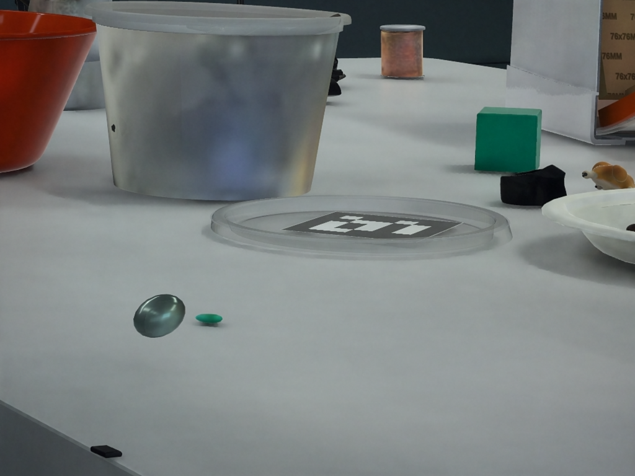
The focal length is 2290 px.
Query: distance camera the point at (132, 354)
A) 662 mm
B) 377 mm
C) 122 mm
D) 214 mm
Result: A
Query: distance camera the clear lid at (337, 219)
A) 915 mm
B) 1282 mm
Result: A
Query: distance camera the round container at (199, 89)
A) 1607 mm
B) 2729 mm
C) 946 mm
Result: C
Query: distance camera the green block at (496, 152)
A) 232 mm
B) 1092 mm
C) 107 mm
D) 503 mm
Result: B
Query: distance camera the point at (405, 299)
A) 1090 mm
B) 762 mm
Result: B
